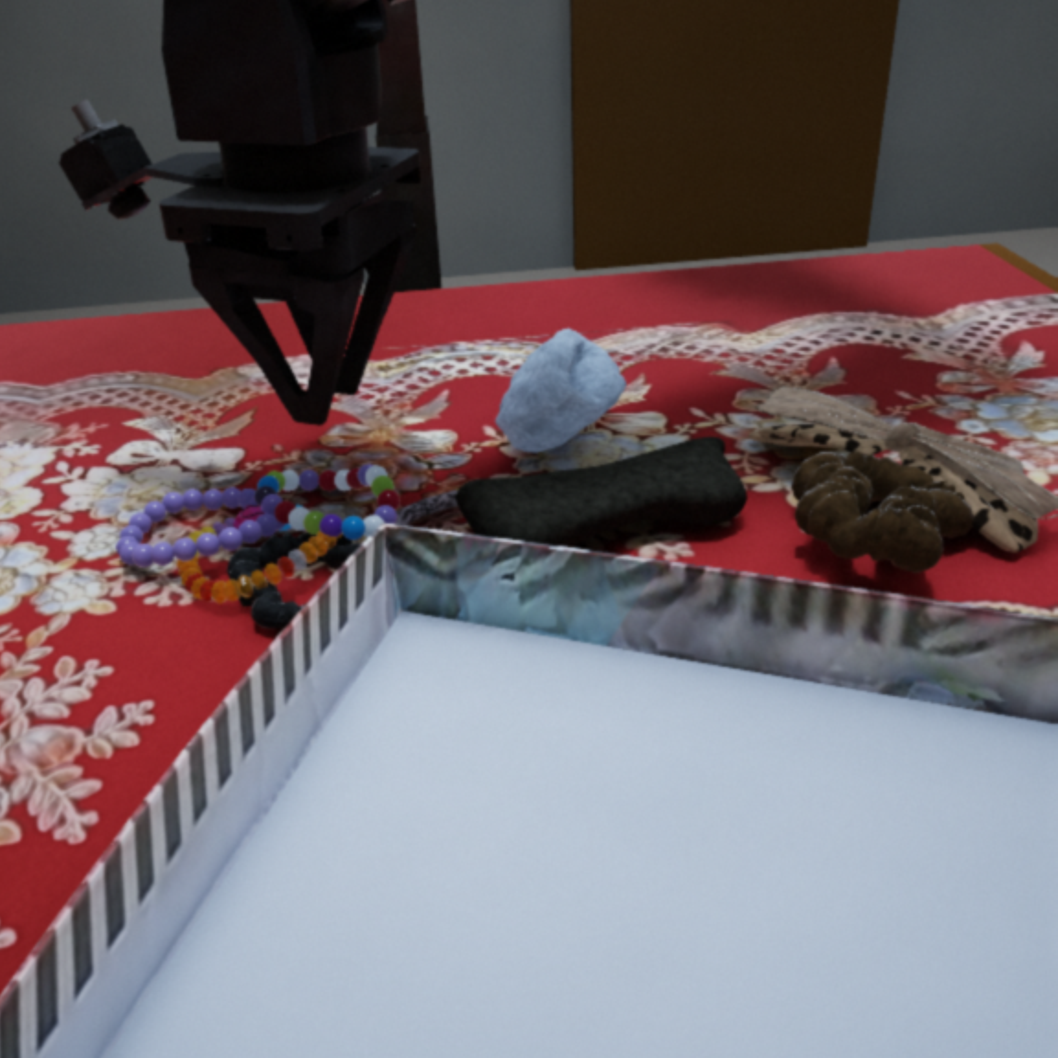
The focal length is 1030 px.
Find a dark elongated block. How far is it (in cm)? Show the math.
Position in the image: (592, 493)
Edge pixels: (470, 525), (738, 475)
Size in pixels = sqrt((738 - 470)^2 + (525 - 475)^2) = 273 px
Actual size: about 11.4 cm
Distance from the camera = focal length * actual size / size in pixels = 1030 * 11.4 / 273 = 43.0 cm
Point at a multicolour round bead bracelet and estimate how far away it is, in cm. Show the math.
Position in the image: (338, 480)
Edge pixels: (261, 508), (400, 499)
Size in pixels = sqrt((400 - 261)^2 + (508 - 499)^2) = 139 px
Actual size: about 6.1 cm
Distance from the camera = focal length * actual size / size in pixels = 1030 * 6.1 / 139 = 45.2 cm
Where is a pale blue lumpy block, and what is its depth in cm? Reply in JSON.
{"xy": [551, 416], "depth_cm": 46.3}
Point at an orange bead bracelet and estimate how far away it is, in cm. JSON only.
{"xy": [186, 572], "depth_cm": 41.6}
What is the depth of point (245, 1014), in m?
0.256
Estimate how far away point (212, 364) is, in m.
0.625
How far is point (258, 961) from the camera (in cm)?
26.9
